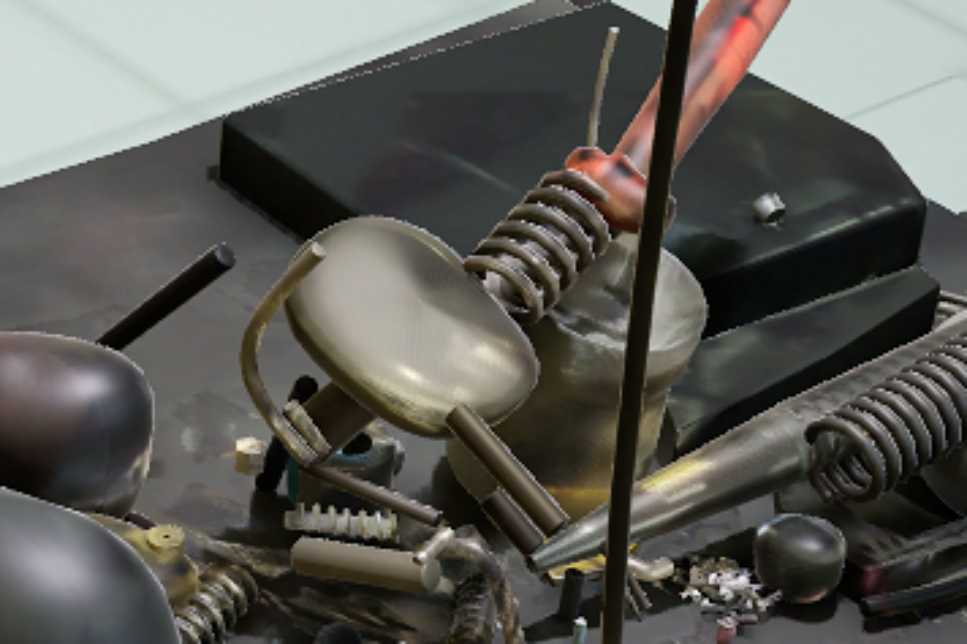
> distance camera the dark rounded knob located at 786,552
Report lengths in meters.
1.121 metres
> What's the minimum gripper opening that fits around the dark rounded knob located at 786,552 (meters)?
0.027 metres
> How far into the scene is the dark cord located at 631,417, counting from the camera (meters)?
0.651 metres
